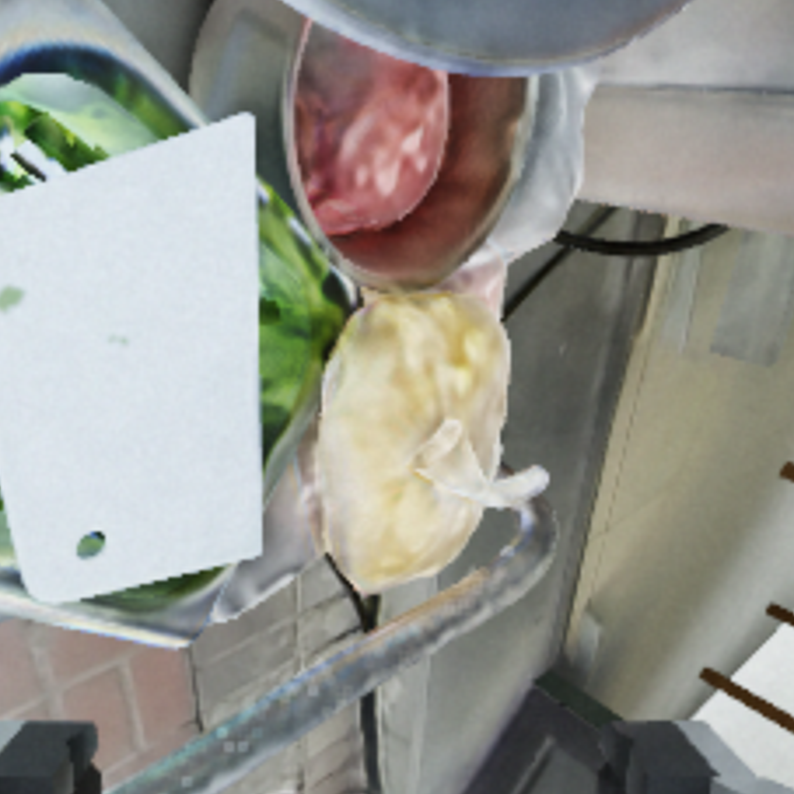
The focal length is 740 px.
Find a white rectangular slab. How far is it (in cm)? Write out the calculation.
Position in the image: (131, 414)
Endpoints: (94, 164), (190, 573)
Apparent size = √((190 − 94)² + (573 − 164)²) = 420 px
Physical size ≈ 13.5 cm
Depth = focal length × physical size ÷ apparent size = 740 × 13.5 ÷ 420 = 23.8 cm
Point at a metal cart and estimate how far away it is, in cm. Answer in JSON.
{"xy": [466, 599], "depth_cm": 31.9}
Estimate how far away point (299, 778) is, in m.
1.474
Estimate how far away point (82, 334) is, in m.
0.199
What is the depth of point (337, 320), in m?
0.266
